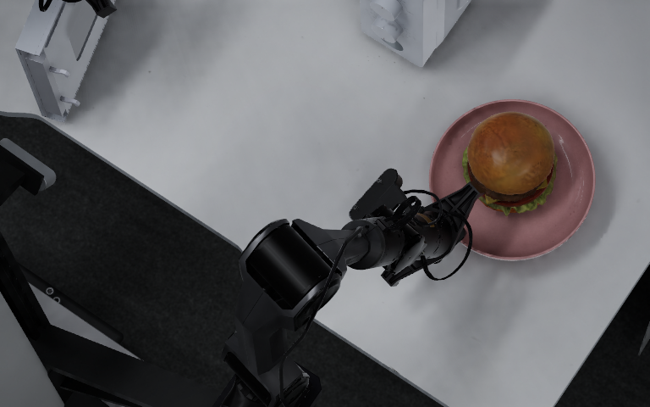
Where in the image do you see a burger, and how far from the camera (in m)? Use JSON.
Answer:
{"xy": [498, 157], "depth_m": 3.095}

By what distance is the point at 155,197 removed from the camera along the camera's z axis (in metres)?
4.006

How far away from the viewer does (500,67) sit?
10.701 feet

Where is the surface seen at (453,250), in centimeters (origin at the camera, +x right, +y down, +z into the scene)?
(16.2, 5.9, 319.1)

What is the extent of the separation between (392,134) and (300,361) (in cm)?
76.6

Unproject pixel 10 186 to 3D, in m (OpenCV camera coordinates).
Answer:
(-0.341, -0.019, 2.745)

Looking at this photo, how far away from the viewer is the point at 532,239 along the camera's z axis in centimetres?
316.6

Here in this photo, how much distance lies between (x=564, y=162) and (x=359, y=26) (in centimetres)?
32.7

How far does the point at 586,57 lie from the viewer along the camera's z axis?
3.262 metres

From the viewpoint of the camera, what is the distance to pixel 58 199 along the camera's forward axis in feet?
13.157

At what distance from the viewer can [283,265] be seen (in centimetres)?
269.2

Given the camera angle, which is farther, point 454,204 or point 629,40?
point 629,40

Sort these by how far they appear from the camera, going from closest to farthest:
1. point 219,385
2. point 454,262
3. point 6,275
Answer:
point 6,275, point 454,262, point 219,385

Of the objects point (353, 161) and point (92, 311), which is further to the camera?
point (92, 311)

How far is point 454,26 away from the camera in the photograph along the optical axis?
328.0cm

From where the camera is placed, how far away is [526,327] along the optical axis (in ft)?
10.360

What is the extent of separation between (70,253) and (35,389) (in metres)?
0.829

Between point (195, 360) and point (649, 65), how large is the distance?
100.3 cm
